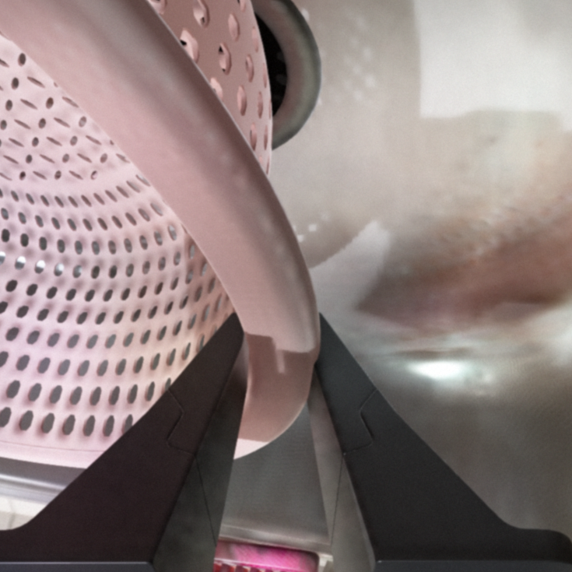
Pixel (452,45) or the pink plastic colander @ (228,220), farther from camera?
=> pixel (452,45)
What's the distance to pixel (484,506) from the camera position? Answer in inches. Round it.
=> 3 inches
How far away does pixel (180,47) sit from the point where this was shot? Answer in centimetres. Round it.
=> 6 centimetres
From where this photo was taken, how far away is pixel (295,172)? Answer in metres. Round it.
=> 0.25 metres
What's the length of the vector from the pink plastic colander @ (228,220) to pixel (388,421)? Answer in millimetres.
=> 46 millimetres
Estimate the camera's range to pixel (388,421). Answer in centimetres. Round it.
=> 10 centimetres
